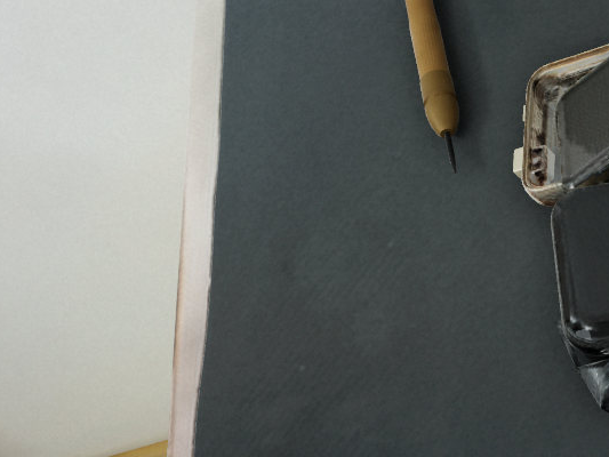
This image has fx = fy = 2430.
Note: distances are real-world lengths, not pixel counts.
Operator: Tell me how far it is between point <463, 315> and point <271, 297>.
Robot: 6.6 cm
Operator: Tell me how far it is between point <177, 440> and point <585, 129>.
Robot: 14.1 cm
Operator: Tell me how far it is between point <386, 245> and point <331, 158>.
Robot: 4.0 cm
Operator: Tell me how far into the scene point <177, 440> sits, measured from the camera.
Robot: 64.3 cm
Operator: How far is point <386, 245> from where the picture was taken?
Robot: 62.8 cm
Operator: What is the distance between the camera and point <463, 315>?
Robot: 60.0 cm
